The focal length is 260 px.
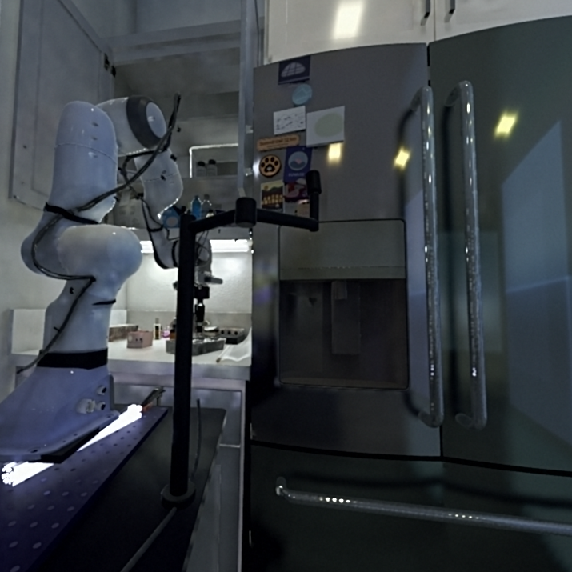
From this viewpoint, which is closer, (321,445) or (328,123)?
(321,445)

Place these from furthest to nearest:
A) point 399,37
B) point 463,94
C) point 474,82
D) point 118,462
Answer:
point 399,37, point 474,82, point 463,94, point 118,462

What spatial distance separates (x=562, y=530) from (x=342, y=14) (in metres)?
1.42

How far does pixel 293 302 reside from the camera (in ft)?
2.38

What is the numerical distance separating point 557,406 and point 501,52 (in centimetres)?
82.0

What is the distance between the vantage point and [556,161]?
0.70 m

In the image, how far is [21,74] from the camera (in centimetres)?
79.0

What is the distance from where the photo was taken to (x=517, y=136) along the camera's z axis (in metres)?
0.71

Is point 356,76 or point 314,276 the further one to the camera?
point 356,76

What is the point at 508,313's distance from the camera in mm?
661

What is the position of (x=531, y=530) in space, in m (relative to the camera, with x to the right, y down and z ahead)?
(0.461, 0.485, 0.554)

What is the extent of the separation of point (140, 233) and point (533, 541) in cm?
153.9

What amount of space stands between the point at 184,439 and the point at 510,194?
0.85 m

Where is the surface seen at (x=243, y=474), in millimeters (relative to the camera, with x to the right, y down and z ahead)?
(-149, 592, 747)

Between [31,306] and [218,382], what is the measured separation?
779 millimetres

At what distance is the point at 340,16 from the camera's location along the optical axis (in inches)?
35.75

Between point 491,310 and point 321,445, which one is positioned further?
point 491,310

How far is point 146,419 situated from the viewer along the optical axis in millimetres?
526

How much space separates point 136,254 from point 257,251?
0.31 meters

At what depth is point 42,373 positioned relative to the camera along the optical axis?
15.02 inches

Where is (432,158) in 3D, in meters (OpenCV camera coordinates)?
(0.300, -0.269, 0.641)

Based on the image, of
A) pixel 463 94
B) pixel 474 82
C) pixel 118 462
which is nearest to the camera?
pixel 118 462

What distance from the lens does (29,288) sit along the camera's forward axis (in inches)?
32.24
